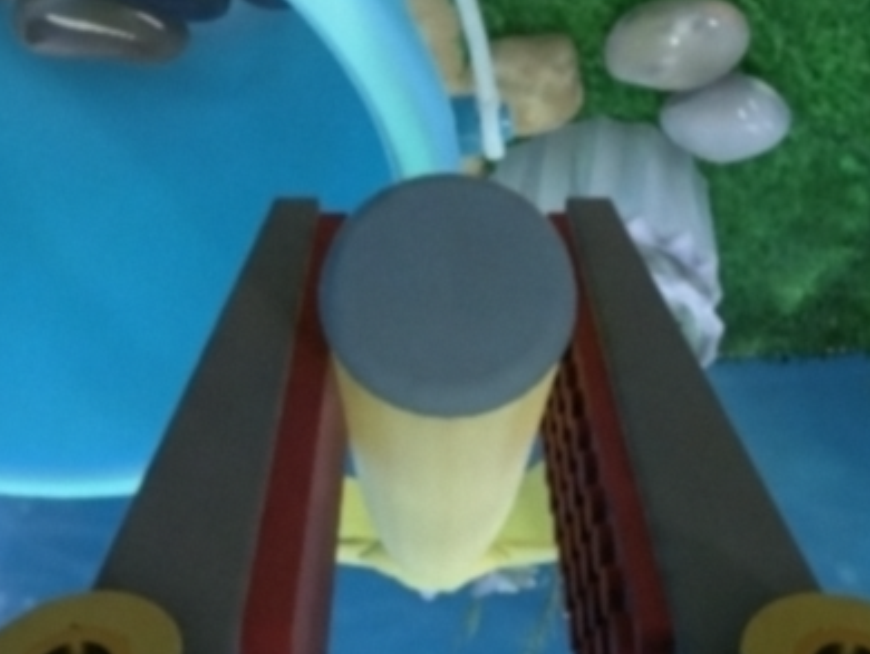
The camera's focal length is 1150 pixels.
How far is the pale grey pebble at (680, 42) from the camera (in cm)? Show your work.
True size ≈ 4.8 cm
Edges: (606, 42), (747, 42)
Size in pixels = 747 − 606 = 141 px
Distance = focal length × true size / size in pixels = 1150 × 4.8 / 141 = 39.1 cm
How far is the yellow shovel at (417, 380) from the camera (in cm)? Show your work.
True size ≈ 1.7 cm
Edges: (339, 380), (552, 380)
Size in pixels = 552 − 339 = 213 px
Distance = focal length × true size / size in pixels = 1150 × 1.7 / 213 = 9.2 cm
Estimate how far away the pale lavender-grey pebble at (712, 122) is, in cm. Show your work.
True size ≈ 4.2 cm
Edges: (671, 138), (782, 98)
Size in pixels = √((782 − 671)² + (138 − 98)²) = 118 px
Distance = focal length × true size / size in pixels = 1150 × 4.2 / 118 = 40.9 cm
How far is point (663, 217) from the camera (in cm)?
41.3
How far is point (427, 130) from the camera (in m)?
0.214
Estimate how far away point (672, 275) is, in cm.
39.3
